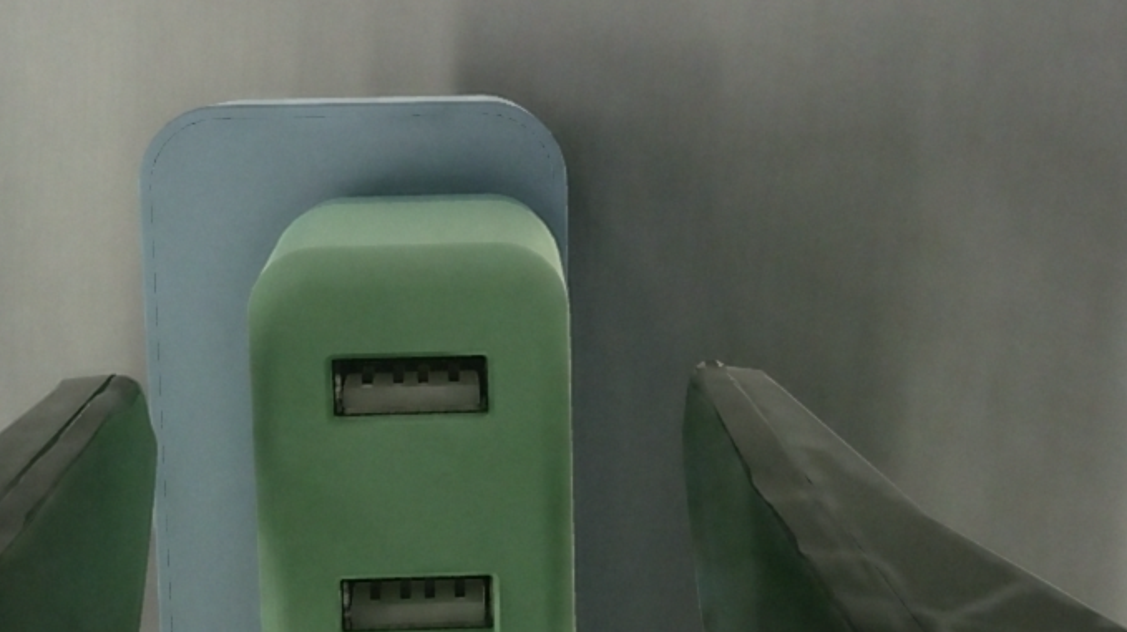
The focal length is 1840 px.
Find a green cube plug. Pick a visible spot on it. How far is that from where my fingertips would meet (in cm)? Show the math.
Where the fingertips would meet: at (410, 356), depth ≈ 14.3 cm
Green cube plug: at (349, 317), depth ≈ 14.5 cm
Forward = object depth - fingertip depth = 14.5 - 14.3 = 0.2 cm
Right of the fingertips ≈ -0.5 cm
Down from the fingertips ≈ -0.3 cm
Distance = √(forward² + right² + down²) = √(0.2² + (-0.5)² + (-0.3)²) = 0.6 cm
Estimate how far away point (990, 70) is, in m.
0.174
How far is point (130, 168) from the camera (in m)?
0.281
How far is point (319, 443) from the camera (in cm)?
14.7
